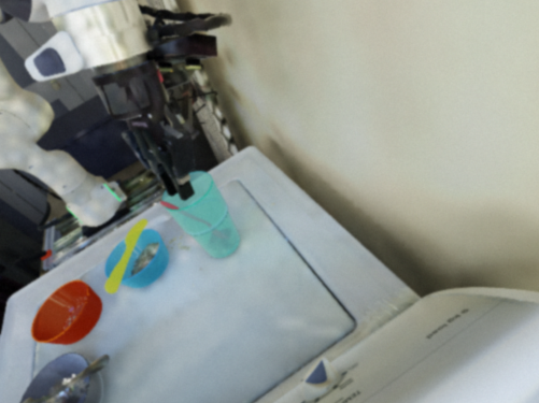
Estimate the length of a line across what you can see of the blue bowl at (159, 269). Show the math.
Physical size ≈ 10.8 cm
Edge pixels: (138, 288), (159, 235)
Size in pixels = √((159 − 138)² + (288 − 235)²) = 57 px
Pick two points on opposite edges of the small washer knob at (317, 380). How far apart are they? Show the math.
Physical size ≈ 3.7 cm
Edge pixels: (302, 395), (332, 366)
Size in pixels = √((332 − 302)² + (395 − 366)²) = 42 px
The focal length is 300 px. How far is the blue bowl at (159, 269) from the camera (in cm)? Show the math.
Depth = focal length × physical size ÷ size in pixels = 300 × 10.8 ÷ 57 = 56.8 cm
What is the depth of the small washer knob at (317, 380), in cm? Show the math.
Depth = focal length × physical size ÷ size in pixels = 300 × 3.7 ÷ 42 = 26.4 cm
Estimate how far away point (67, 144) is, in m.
1.151
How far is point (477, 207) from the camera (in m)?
0.295
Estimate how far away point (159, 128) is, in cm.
36.1
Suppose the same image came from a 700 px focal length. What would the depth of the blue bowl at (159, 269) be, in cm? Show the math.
Depth = focal length × physical size ÷ size in pixels = 700 × 10.8 ÷ 57 = 132.6 cm
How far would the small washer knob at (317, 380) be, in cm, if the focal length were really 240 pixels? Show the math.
Depth = focal length × physical size ÷ size in pixels = 240 × 3.7 ÷ 42 = 21.1 cm
